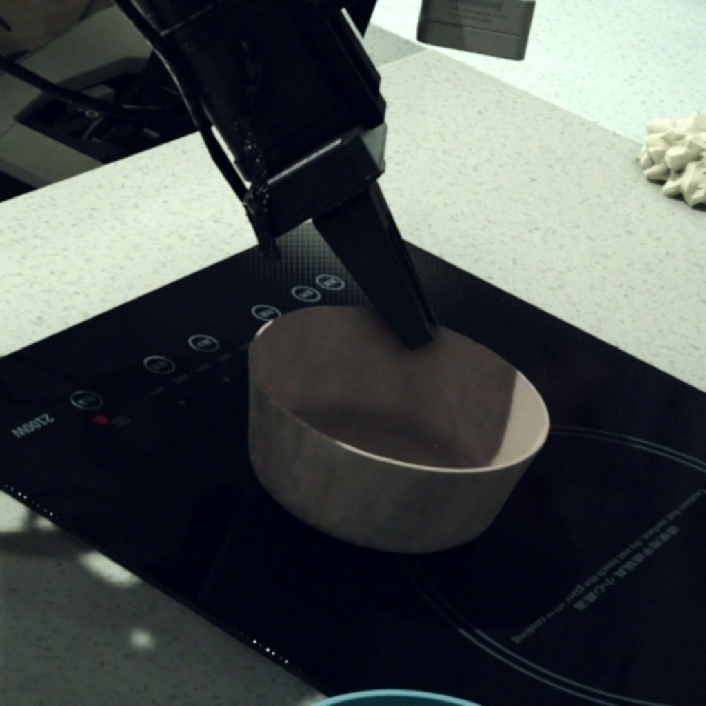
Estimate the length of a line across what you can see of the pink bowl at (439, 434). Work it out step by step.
Actual size ~ 10.5 cm
Opposite edges: (249, 396), (526, 468)
Size in the image = sqrt((526 - 249)**2 + (468 - 396)**2) = 286 px
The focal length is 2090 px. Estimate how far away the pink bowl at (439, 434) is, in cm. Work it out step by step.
Depth = focal length * actual size / size in the image = 2090 * 10.5 / 286 = 76.7 cm
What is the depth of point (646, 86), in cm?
129.1
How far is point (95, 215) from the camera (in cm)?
99.4
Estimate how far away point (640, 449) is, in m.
0.902
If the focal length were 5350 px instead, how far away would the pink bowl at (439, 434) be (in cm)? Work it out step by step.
Depth = focal length * actual size / size in the image = 5350 * 10.5 / 286 = 196.4 cm
